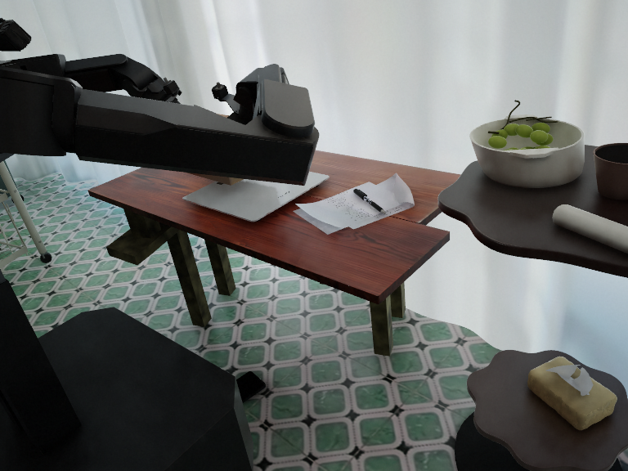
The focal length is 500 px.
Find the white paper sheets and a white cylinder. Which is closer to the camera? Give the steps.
White paper sheets: at (390, 190), depth ≈ 116.1 cm
White cylinder: at (563, 212), depth ≈ 66.3 cm
Depths: 66.3 < 116.1
Answer: white cylinder
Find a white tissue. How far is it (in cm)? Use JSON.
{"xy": [585, 379], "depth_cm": 88.7}
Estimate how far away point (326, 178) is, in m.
1.23
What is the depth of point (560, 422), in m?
0.93
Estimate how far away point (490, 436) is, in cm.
92.8
